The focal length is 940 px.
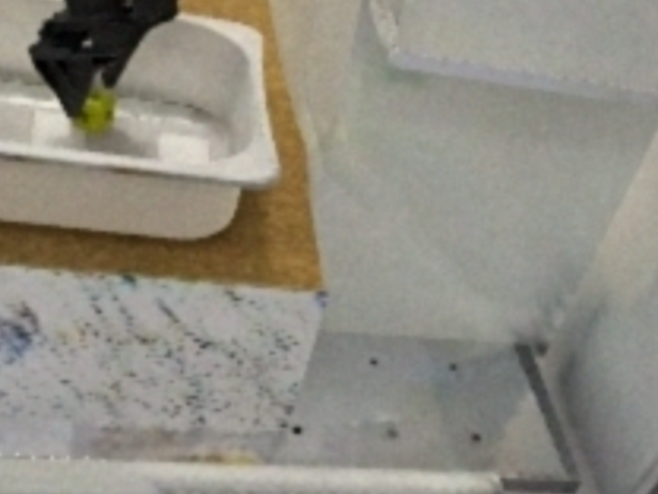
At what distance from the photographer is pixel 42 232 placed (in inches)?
32.33

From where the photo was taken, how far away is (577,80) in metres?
0.778

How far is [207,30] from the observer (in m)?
0.981

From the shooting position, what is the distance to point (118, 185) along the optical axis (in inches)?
31.23

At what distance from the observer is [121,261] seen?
817mm

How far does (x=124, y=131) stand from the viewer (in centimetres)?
96.2

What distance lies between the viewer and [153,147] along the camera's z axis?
0.952 meters

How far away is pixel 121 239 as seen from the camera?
84.0 centimetres

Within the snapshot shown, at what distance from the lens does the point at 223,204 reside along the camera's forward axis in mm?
846
